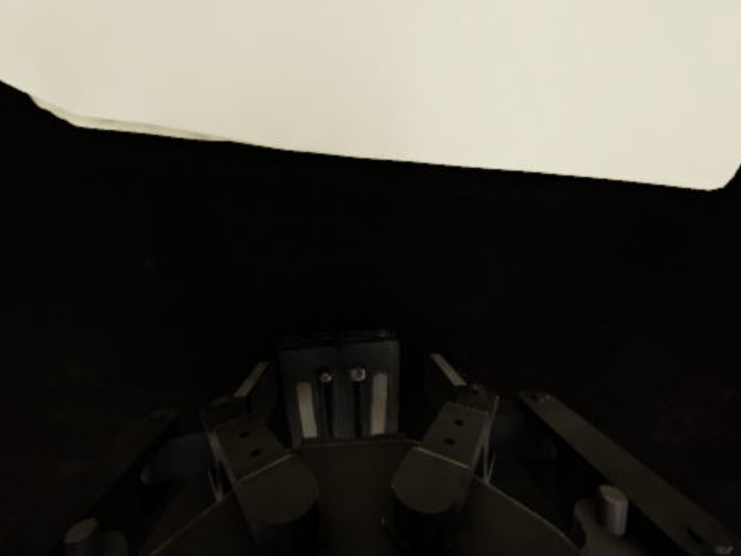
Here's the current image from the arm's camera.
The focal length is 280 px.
In the gripper frame, the vertical correction needed to align with the spot at column 52, row 459 is 59 mm down.
On the wrist cam picture, the spot at column 329, row 398 is away from where the fingers aim, vertically, by 19 mm down.
Relative to the end effector, the spot at column 329, row 398 falls on the left.
To be level with the spot at column 715, row 464, the gripper must still advance 44 mm.
Along where the gripper points, the separation between its tips and the spot at column 52, row 459 is 17 mm.
Measured along the approach axis, the fingertips are short of the spot at column 329, row 398 by 8 mm.
The lateral and vertical move bringing the gripper in line with the spot at column 715, row 464 is 286 mm to the right and 102 mm down.
